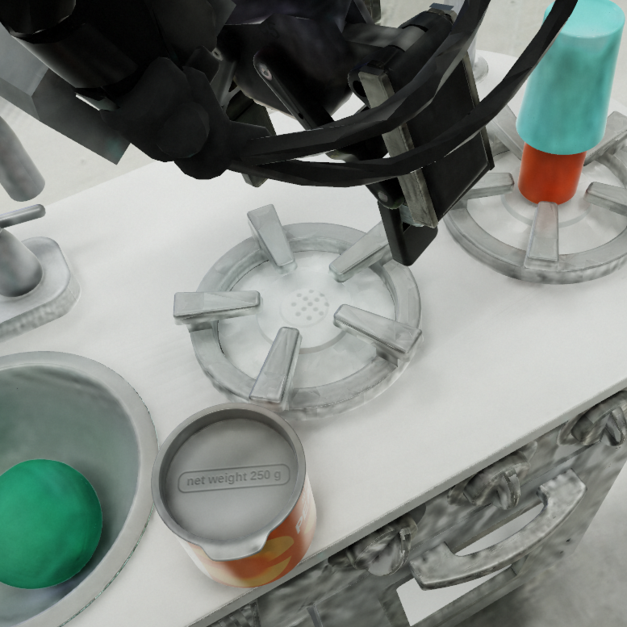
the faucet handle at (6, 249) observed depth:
0.42 m
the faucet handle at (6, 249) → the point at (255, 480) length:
0.21 m
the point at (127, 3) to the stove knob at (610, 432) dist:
0.38 m
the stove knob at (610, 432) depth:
0.42 m
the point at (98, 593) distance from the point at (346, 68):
0.26 m
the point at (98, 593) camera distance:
0.34 m
